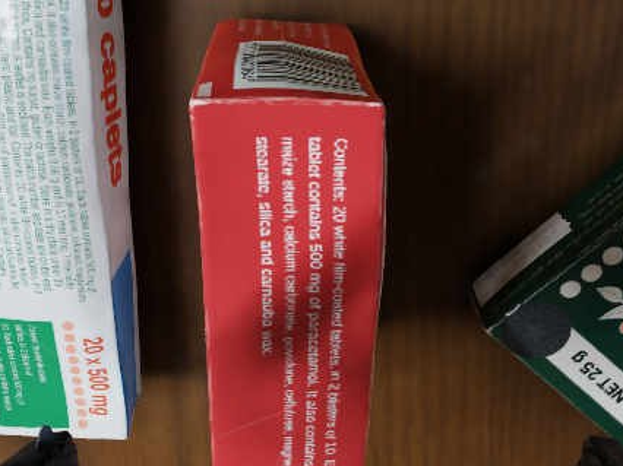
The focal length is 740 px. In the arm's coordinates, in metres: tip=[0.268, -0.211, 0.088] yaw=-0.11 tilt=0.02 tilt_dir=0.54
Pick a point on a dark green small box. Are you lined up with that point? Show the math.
Dark green small box: at (616, 268)
Going straight down, the gripper lands at: (323, 332)
Error right in the picture ≈ 0.069 m
Error up in the picture ≈ -0.008 m, after correcting for the viewing angle (in raw pixels, the point is above the landing spot)
Picture right, in the arm's axes = (cos(yaw), sin(yaw)) = (cos(-0.11), sin(-0.11)) = (0.994, -0.110)
Picture up, in the arm's axes = (-sin(yaw), cos(yaw)) = (0.110, 0.994)
Move = error right × picture right + error up × picture up = 0.069 × (0.994, -0.110) + (-0.008) × (0.110, 0.994) = (0.068, -0.016) m
Target = tip + move = (0.268, -0.211) + (0.068, -0.016) = (0.336, -0.227) m
Distance to move = √(0.068² + (-0.016)²) = 0.070 m
Lined up (within 0.02 m)? 0.070 ≥ 0.02, so no
